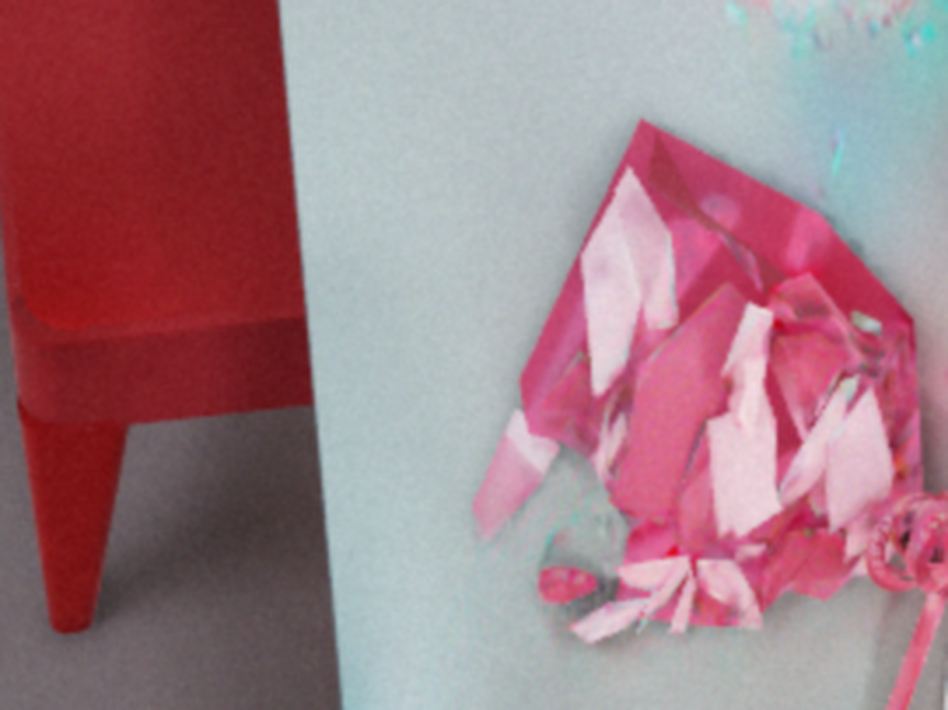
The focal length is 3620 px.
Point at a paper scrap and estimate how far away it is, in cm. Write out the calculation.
Position in the image: (697, 351)
Edges: (650, 520), (703, 301)
Apparent size = √((703 − 650)² + (520 − 301)²) = 225 px
Physical size ≈ 12.6 cm
Depth = focal length × physical size ÷ apparent size = 3620 × 12.6 ÷ 225 = 202.7 cm
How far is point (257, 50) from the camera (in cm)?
238.3
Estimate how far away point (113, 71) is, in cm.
237.1
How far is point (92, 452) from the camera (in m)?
2.456
